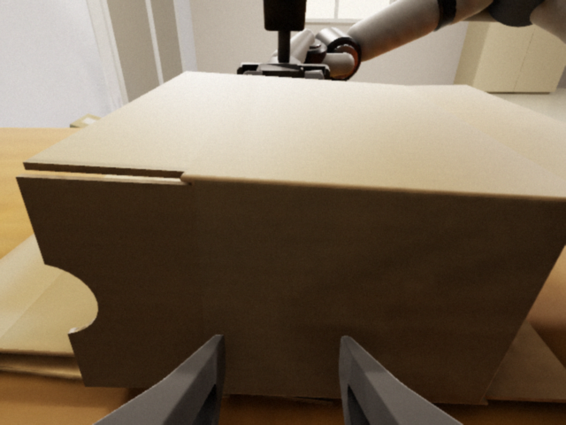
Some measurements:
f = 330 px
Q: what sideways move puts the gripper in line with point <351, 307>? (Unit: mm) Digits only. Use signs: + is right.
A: +26
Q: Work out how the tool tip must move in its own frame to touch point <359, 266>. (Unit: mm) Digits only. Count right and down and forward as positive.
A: [+27, -24, +14]
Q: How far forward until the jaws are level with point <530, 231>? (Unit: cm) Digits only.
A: 1
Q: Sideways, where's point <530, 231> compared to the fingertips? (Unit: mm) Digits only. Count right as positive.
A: +81
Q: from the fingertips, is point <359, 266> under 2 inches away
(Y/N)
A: Y
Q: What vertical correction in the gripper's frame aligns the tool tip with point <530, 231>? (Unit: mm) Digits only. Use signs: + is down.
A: -38
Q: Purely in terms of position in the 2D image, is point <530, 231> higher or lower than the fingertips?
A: higher
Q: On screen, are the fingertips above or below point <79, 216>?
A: below
